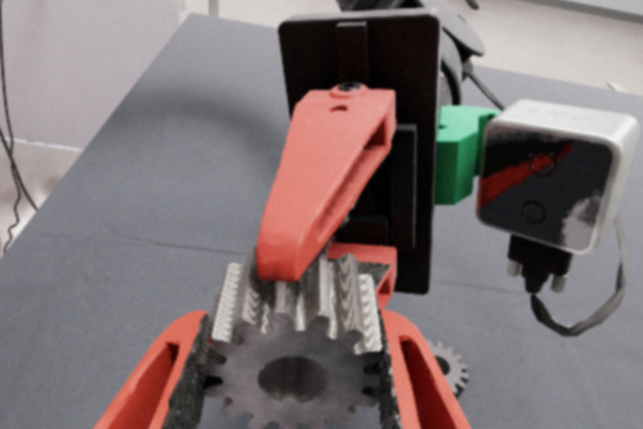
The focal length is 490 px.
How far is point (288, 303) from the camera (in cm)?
9.7
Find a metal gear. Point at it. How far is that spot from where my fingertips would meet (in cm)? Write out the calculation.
Where the fingertips would meet: at (292, 312), depth ≈ 11.6 cm
Metal gear: at (245, 356), depth ≈ 10.2 cm
Forward = object depth - fingertip depth = 10.2 - 11.6 = -1.4 cm
Right of the fingertips ≈ -0.9 cm
Down from the fingertips ≈ 0.7 cm
Distance = √(forward² + right² + down²) = √((-1.4)² + (-0.9)² + 0.7²) = 1.8 cm
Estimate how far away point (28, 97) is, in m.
1.24
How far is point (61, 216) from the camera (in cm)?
40.4
